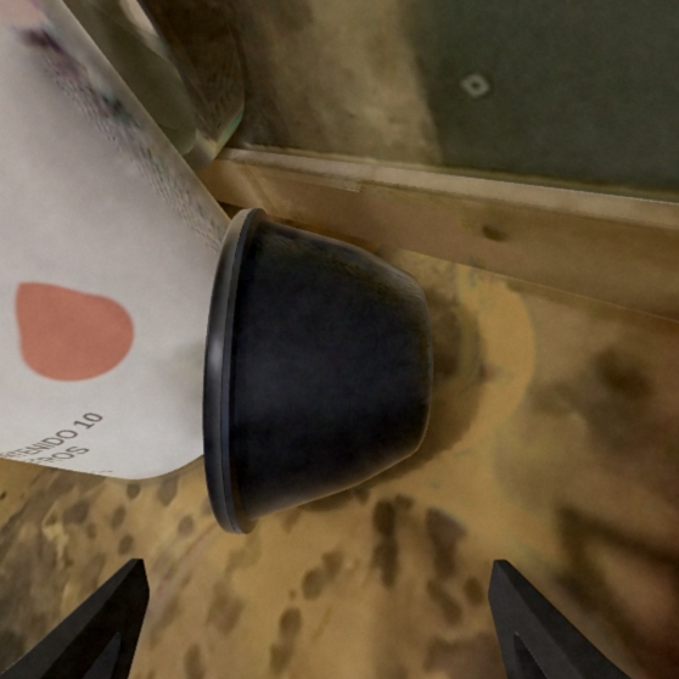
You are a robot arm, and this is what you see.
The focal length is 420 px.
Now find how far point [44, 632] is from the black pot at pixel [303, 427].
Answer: 25.2 cm
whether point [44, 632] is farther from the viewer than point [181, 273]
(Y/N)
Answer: Y
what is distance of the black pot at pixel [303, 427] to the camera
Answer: 15.1 cm
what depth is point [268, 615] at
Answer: 22.6 cm
